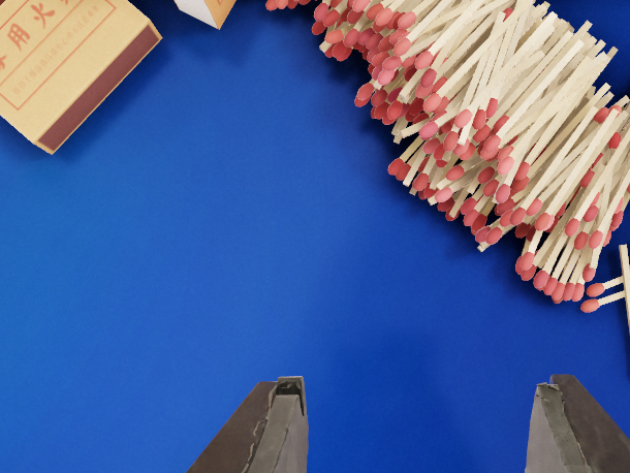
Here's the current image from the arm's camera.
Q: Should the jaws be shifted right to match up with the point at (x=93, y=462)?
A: no
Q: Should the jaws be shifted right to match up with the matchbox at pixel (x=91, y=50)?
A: no
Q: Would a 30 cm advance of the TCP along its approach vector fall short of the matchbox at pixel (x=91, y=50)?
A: no
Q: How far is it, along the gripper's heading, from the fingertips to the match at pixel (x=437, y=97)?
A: approximately 14.1 cm
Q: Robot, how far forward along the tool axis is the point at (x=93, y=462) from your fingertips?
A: approximately 9.4 cm
